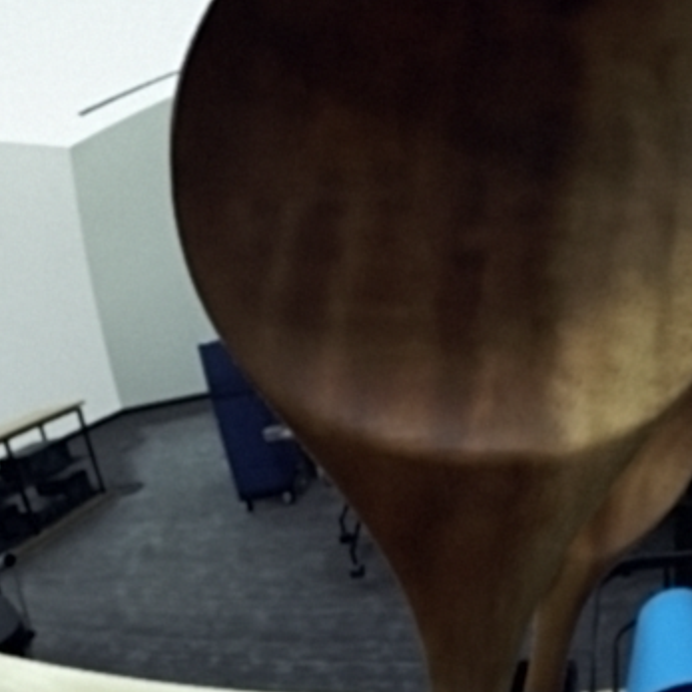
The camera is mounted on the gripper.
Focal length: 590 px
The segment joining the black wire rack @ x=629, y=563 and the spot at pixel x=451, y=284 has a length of 31.3 centimeters.
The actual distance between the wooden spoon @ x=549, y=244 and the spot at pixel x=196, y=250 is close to 4.2 centimeters.
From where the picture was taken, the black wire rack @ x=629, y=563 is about 30.6 centimeters away.
